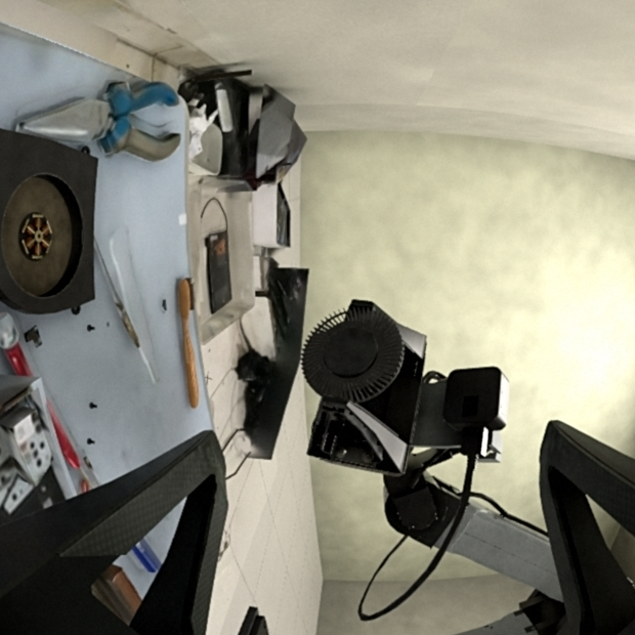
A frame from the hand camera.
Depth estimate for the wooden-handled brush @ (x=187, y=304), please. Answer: 33.4cm.
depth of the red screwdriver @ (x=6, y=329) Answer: 14.1cm.
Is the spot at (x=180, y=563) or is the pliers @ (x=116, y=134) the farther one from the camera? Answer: The pliers @ (x=116, y=134).
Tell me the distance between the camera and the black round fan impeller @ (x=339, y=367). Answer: 21.1cm.
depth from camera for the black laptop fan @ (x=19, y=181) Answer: 14.0cm.
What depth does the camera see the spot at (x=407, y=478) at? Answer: 31.5cm.
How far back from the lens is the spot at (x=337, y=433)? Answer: 24.8cm.
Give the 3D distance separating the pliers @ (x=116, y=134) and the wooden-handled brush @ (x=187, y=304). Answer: 16.2cm.
